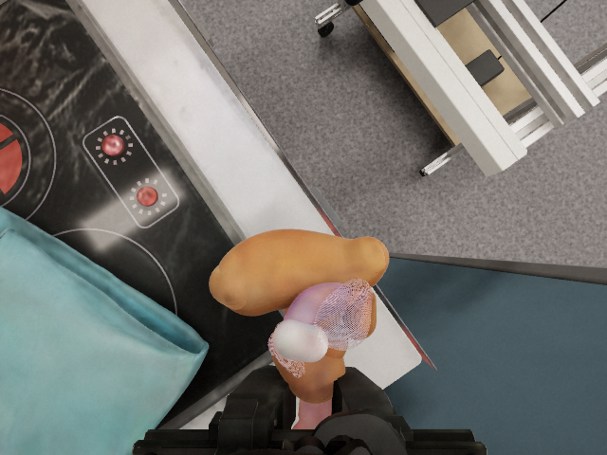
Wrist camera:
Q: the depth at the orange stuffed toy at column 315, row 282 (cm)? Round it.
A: About 12 centimetres from the camera.
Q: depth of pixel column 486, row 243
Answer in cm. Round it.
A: 85 centimetres or so.
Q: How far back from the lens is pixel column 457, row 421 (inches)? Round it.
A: 8 inches.
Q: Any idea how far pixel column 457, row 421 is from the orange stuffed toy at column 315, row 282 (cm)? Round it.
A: Somewhere around 15 centimetres.
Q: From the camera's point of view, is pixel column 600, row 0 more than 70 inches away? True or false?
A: False
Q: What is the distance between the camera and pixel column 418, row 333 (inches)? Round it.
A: Pixel column 418, row 333 sits about 13 inches away.
